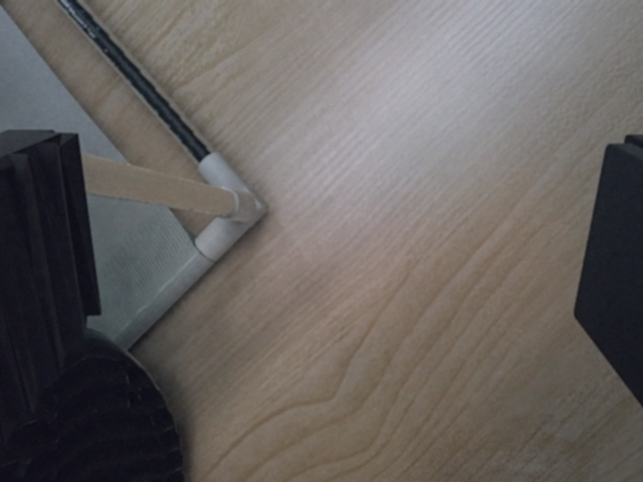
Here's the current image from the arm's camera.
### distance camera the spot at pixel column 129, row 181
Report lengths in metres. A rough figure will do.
0.15 m

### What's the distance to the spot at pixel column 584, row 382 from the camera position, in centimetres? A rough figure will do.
21 cm

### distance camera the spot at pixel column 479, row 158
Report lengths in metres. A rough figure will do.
0.22 m

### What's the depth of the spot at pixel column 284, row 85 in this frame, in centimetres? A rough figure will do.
24 cm

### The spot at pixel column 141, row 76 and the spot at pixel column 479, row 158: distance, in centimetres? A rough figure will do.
14 cm

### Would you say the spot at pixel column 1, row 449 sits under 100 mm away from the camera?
No

